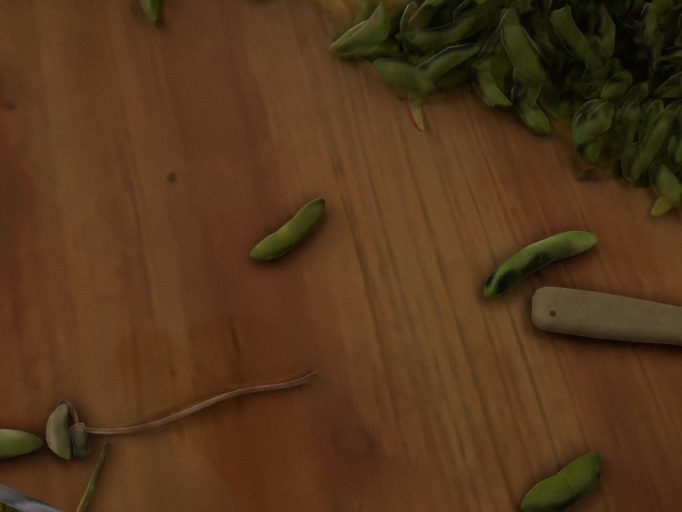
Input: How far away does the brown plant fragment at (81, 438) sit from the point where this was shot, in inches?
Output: 12.7 inches
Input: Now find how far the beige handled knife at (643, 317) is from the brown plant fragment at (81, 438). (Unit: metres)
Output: 0.271 metres
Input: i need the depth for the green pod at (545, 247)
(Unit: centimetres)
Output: 35.7 centimetres
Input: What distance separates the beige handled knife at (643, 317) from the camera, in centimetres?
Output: 34.3 centimetres
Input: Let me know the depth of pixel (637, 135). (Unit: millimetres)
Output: 387 millimetres
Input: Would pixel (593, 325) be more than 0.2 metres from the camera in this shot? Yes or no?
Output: yes
